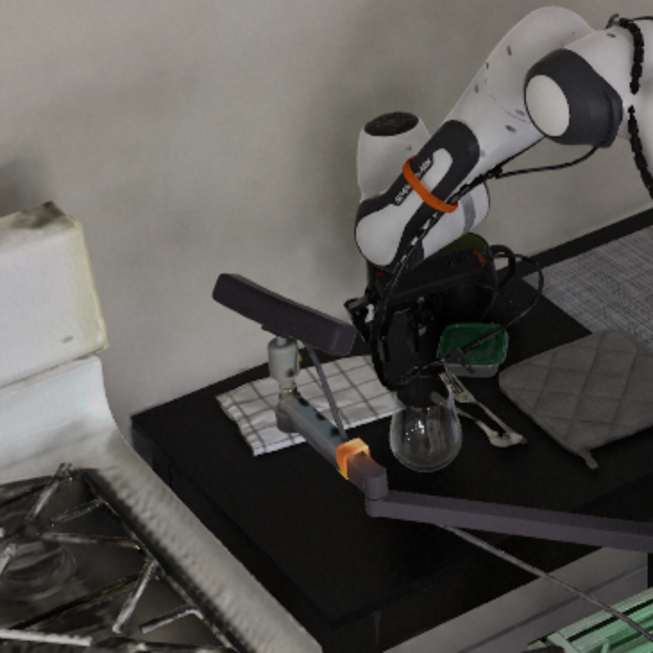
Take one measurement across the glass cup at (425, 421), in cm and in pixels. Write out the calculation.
Actual size ~ 11.9 cm
Edge pixels: (425, 376), (425, 472)
Size in the image = 472 - 376 = 96 px
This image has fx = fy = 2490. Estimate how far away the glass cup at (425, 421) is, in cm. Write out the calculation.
Distance = focal length * actual size / size in the image = 2490 * 11.9 / 96 = 308.7 cm
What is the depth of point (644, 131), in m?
2.63
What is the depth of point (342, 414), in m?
3.21
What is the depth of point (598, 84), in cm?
262.7
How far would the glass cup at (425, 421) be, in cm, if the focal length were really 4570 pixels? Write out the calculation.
Distance = focal length * actual size / size in the image = 4570 * 11.9 / 96 = 566.5 cm
